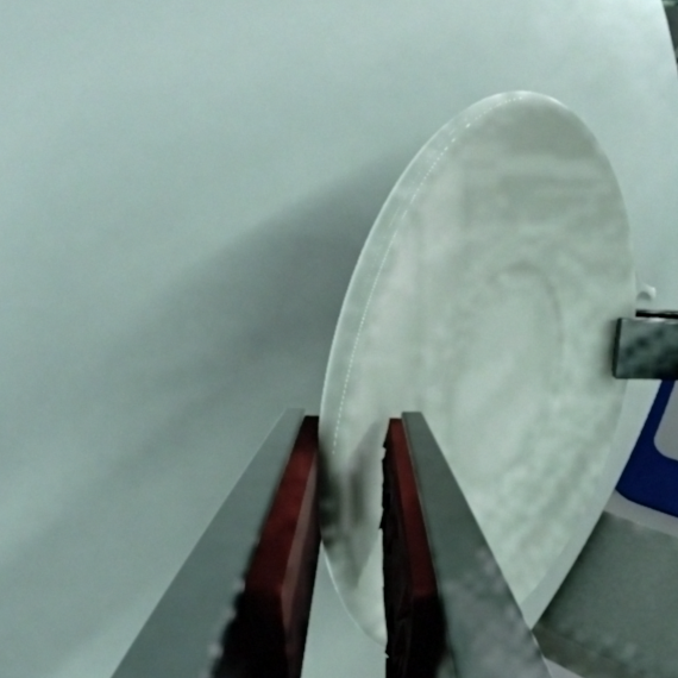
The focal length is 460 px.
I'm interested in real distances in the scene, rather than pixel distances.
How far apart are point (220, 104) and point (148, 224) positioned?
0.107 feet

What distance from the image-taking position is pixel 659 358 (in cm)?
14.0

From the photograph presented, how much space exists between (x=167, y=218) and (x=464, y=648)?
9.3cm

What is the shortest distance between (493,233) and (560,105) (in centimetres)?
3.7

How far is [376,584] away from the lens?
0.078 m

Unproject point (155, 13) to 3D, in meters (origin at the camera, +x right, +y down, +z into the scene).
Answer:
(-0.041, -0.073, 0.079)

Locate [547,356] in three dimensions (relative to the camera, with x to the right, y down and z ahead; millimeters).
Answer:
(66, 5, 135)

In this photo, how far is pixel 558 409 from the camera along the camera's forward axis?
0.143 m

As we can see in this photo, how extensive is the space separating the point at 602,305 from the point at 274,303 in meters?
0.113

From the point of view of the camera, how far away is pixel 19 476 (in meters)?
0.077

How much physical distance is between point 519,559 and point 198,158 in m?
0.148

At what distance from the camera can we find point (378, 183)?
0.129 m

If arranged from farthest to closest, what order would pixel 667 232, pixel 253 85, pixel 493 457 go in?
1. pixel 667 232
2. pixel 493 457
3. pixel 253 85

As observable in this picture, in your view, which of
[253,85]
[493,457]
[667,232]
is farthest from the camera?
[667,232]

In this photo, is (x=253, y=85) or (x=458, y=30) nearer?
(x=253, y=85)

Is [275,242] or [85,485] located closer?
[85,485]

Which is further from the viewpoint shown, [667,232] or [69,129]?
[667,232]

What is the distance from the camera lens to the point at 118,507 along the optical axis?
9.3cm

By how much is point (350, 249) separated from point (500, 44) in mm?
123

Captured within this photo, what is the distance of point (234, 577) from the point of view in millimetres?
33

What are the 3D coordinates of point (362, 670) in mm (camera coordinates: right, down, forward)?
(9, 144, 164)

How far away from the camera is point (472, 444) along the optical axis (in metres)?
0.114

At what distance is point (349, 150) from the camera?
0.120 m
